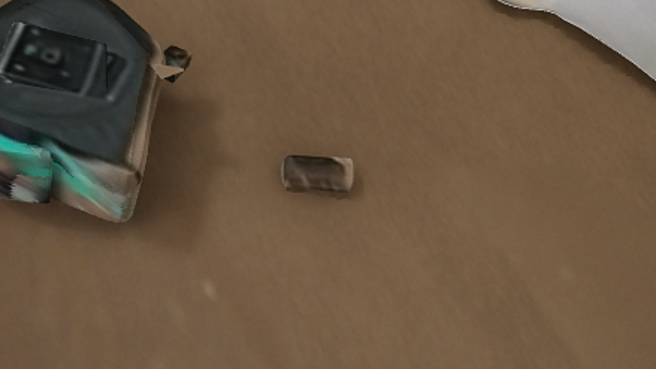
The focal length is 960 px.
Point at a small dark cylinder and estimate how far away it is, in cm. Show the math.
Position in the image: (330, 169)
Edge pixels: (282, 171), (353, 175)
Size in the image = sqrt((353 - 282)**2 + (175 - 171)**2) = 71 px
Real size ~ 2.8 cm
Distance from the camera = focal length * real size / size in the image = 960 * 2.8 / 71 = 37.9 cm
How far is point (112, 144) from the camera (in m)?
0.31
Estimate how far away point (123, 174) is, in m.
0.31
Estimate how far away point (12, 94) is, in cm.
30.7
